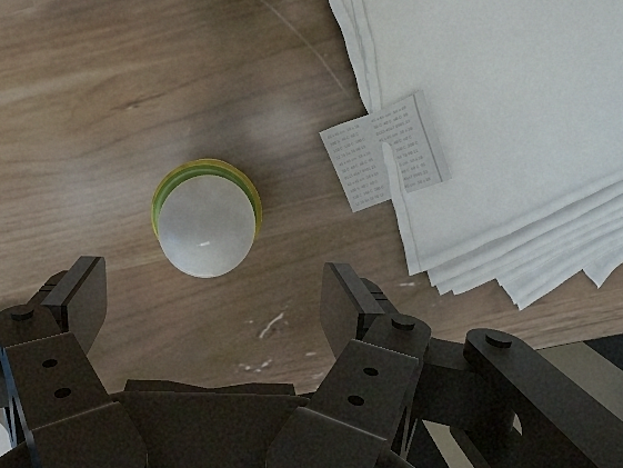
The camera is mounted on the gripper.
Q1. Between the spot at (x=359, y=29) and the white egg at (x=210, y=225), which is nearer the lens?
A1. the white egg at (x=210, y=225)

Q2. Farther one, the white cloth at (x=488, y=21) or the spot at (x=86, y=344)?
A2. the white cloth at (x=488, y=21)

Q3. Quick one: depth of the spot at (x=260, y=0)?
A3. 23.0 centimetres

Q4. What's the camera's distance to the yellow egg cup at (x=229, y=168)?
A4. 21.7 centimetres

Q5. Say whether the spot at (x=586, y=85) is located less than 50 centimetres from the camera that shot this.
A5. yes

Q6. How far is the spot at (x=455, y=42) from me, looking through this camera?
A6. 24.9 centimetres

